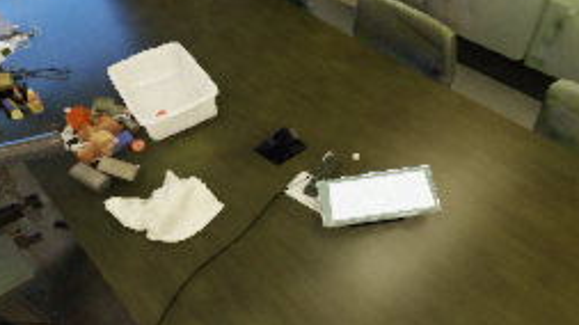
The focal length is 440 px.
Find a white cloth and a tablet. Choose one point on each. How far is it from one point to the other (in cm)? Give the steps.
White cloth: pixel (161, 213), depth ≈ 113.3 cm
Tablet: pixel (392, 186), depth ≈ 116.5 cm
Difference across the image ≈ 60.4 cm
Depth difference = 116.5 - 113.3 = 3.2 cm
Straight-line distance = √(difference across the image² + depth difference²) = √(60.4² + 3.2²) = 60.5 cm
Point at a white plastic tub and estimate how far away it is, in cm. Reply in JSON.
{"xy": [152, 78], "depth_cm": 159.3}
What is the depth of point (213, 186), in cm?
128.2
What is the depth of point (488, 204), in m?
1.177
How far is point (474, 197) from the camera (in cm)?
119.4
